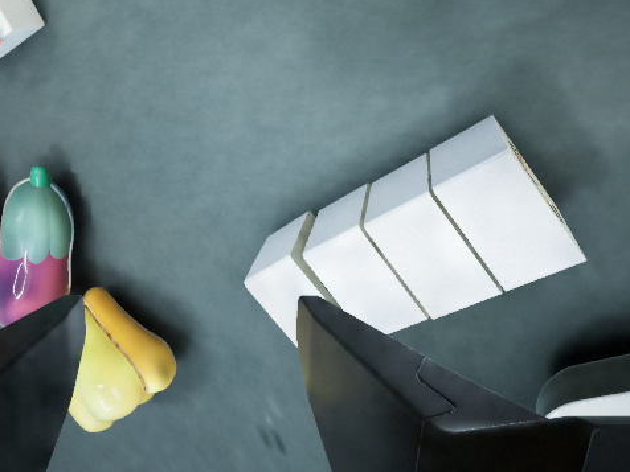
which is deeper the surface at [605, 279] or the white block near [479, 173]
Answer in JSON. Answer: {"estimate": "surface at [605, 279]"}
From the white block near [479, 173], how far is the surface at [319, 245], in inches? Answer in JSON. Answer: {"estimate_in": 2.0}
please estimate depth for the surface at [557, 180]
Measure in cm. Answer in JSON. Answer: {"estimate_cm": 18.7}
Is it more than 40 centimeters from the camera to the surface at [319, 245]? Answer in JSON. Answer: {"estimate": false}
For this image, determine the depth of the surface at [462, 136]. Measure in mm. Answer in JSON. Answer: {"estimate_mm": 177}
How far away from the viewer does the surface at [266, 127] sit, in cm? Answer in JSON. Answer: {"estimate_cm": 19.2}
